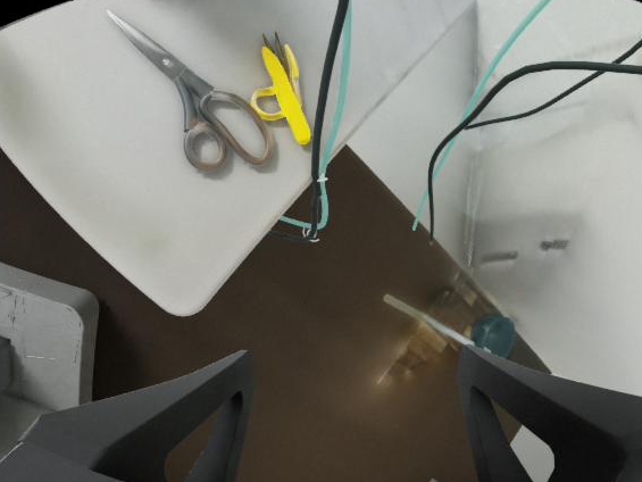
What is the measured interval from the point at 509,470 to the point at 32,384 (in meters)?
0.981

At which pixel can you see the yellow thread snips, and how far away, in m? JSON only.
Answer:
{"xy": [299, 123], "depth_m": 0.355}

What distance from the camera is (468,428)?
0.097 meters

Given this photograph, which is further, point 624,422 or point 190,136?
point 190,136

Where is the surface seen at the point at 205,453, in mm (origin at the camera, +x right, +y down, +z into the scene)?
(-34, 62, 93)

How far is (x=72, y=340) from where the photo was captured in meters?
0.695

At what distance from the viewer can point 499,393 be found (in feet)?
0.257

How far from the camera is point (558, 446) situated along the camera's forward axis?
5.1 cm

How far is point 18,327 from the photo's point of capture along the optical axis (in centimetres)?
64.4

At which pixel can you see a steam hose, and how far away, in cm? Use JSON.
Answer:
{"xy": [345, 46], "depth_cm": 27.5}

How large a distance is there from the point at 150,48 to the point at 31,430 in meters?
0.352

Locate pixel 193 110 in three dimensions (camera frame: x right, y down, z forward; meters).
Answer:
(-0.121, -0.119, 0.318)

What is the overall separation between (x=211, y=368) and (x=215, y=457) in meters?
0.028

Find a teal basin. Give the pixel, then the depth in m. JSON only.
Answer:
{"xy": [494, 329], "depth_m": 1.478}

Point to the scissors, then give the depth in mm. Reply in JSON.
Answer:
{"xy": [152, 52], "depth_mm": 300}

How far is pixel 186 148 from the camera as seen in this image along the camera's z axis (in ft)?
1.047

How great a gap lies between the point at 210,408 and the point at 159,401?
0.020m

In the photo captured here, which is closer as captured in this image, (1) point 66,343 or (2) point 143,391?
(2) point 143,391

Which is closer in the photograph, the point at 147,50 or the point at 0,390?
the point at 147,50

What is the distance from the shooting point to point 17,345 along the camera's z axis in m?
0.644

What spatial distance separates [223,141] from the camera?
33.1cm
